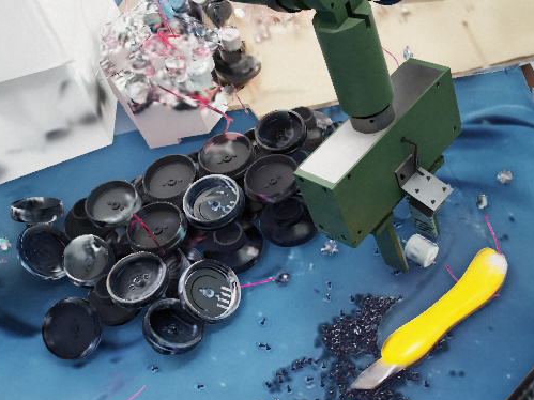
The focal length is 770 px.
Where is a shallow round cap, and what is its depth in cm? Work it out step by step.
Position in the image: (116, 211)
Endpoints: (93, 223), (132, 184)
Size in pixels = √((132 - 93)² + (223 - 184)²) = 55 px
True size ≈ 5.7 cm
Distance = focal length × true size / size in pixels = 770 × 5.7 / 55 = 79.8 cm
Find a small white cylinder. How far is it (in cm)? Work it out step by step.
Position in the image: (425, 258)
Endpoints: (411, 259), (424, 237)
Size in pixels = √((424 - 411)² + (259 - 237)²) = 26 px
True size ≈ 2.4 cm
Distance = focal length × true size / size in pixels = 770 × 2.4 / 26 = 71.1 cm
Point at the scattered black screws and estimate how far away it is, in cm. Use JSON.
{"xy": [340, 345], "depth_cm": 68.1}
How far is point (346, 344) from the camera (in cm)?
68.1
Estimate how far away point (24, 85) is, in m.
0.821
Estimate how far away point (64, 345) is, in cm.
72.7
